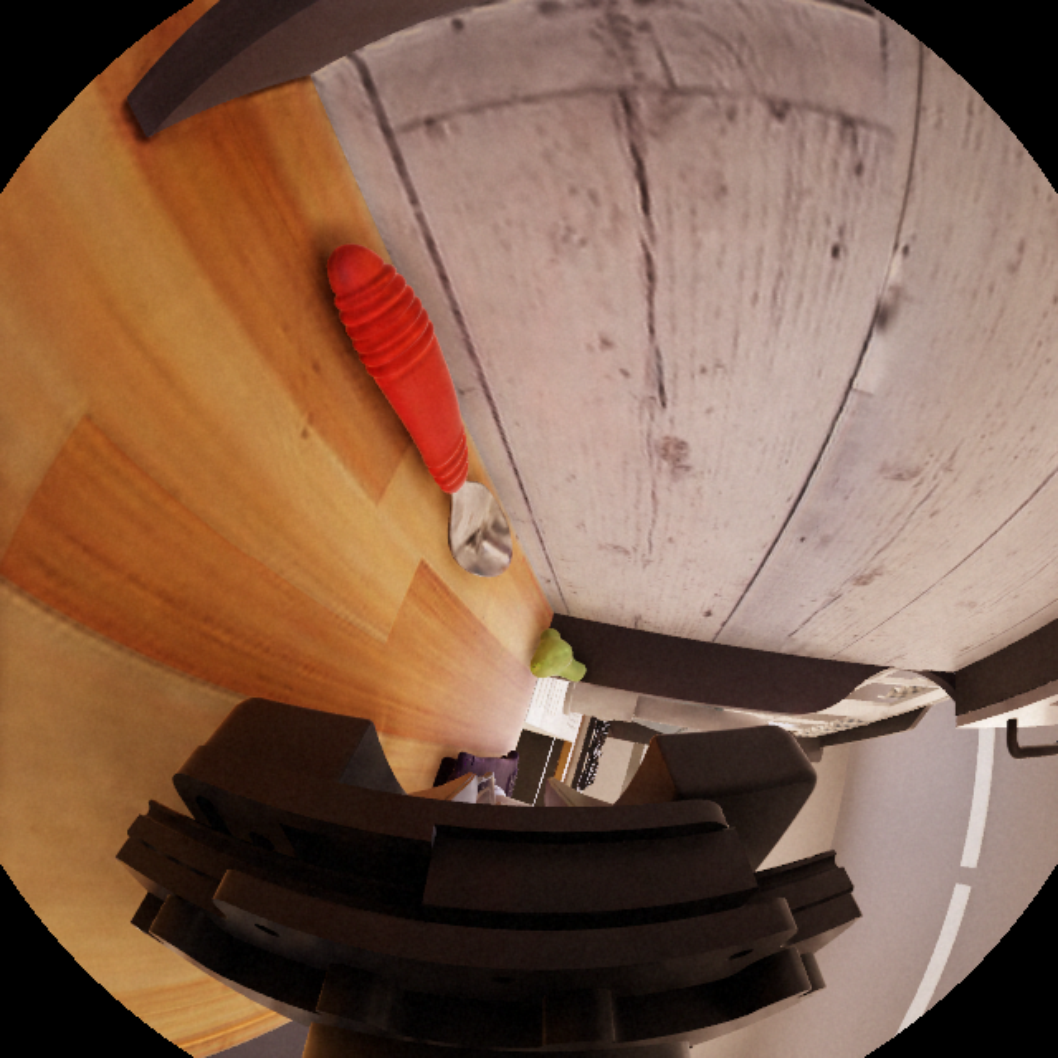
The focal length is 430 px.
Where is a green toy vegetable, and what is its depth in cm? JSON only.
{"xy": [556, 660], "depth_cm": 26.3}
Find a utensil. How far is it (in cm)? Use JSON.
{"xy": [394, 311], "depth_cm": 8.2}
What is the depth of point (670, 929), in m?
0.022
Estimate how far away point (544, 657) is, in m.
0.264
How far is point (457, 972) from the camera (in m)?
0.020
